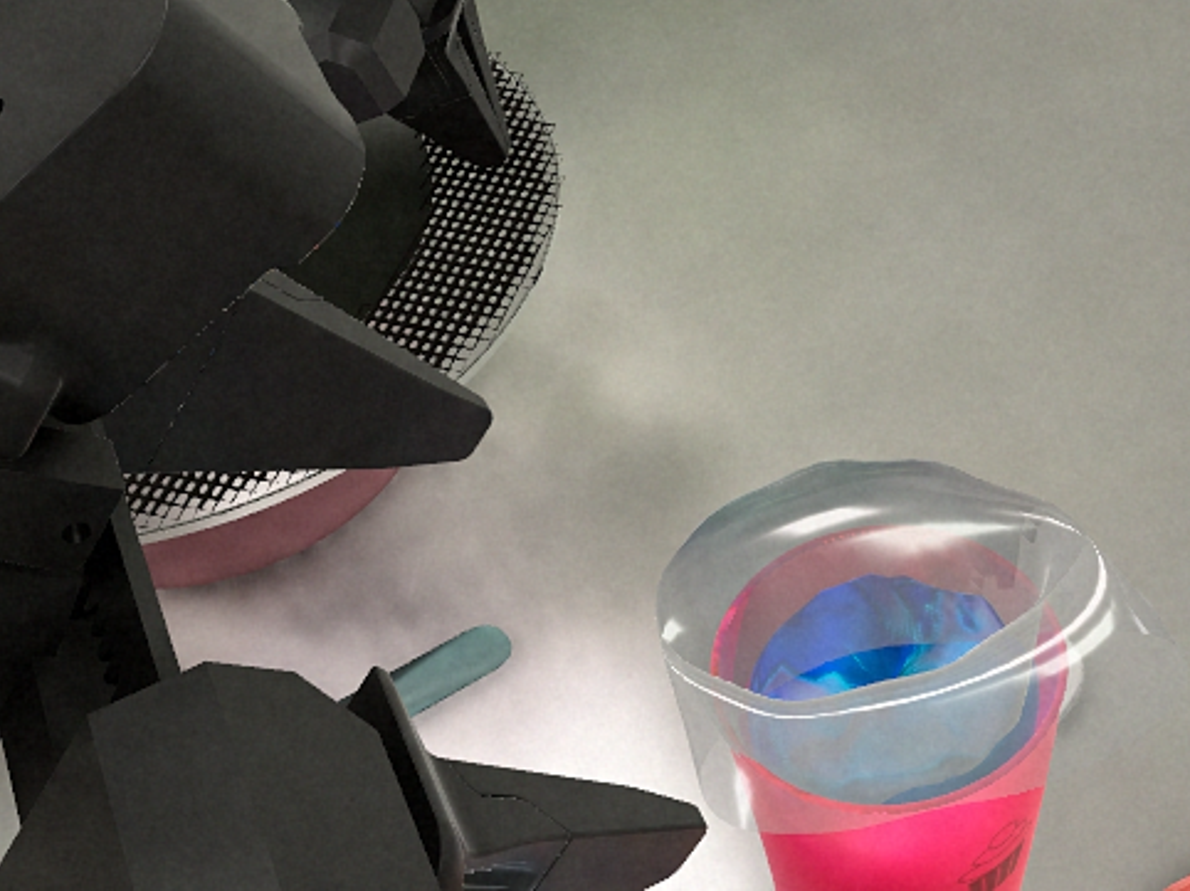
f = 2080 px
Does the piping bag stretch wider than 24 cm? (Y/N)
N
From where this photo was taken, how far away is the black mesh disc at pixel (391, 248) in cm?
Approximately 68.5 cm.
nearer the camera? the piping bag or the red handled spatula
The closer one is the piping bag.
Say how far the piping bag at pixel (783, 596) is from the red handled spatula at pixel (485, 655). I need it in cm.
approx 22.5 cm
